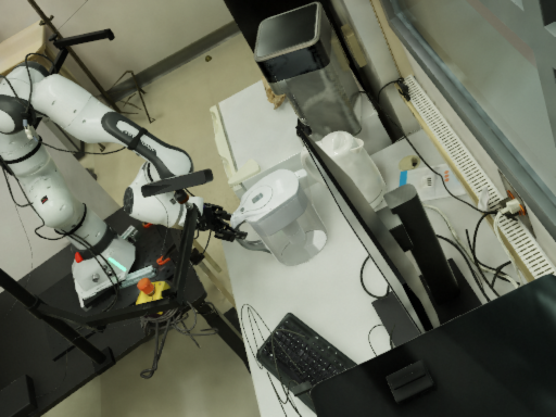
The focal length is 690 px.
What distance is the small black box seen at x=409, y=377 from the camera at?
108 centimetres
which is deeper the long cream slab seen at x=226, y=152 or the black computer monitor seen at x=451, y=293
the long cream slab
depth from camera for the spot at pixel x=434, y=278
165 centimetres
Looking at this photo, would you say the water filter pitcher seen at x=299, y=232 is nearer to the camera than the spot at pixel x=422, y=239? True or false?
false
what is distance of the spot at pixel x=114, y=247 to the camera
208 centimetres
Is the camera more than 50 centimetres away from the spot at pixel x=483, y=408? True or false?
true
Determine the distance from the water filter pitcher seen at x=299, y=232 to the long cream slab seen at x=226, y=152.
52 centimetres
Estimate the camera's range to the spot at pixel x=8, y=217.
253 centimetres
